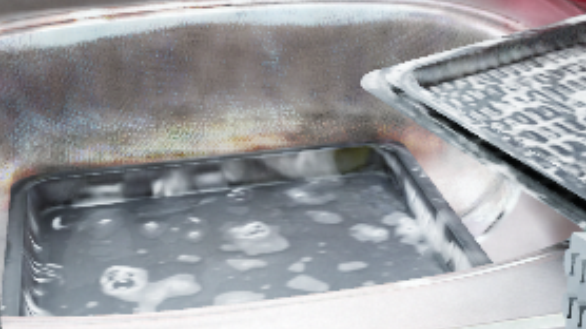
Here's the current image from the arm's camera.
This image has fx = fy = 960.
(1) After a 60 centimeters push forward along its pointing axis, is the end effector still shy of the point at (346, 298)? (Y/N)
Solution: N
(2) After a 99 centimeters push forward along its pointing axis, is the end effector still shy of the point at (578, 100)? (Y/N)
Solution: N
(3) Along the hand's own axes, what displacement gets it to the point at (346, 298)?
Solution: right 1.0 inches / down 2.5 inches / forward 10.6 inches
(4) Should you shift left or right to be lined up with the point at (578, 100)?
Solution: right
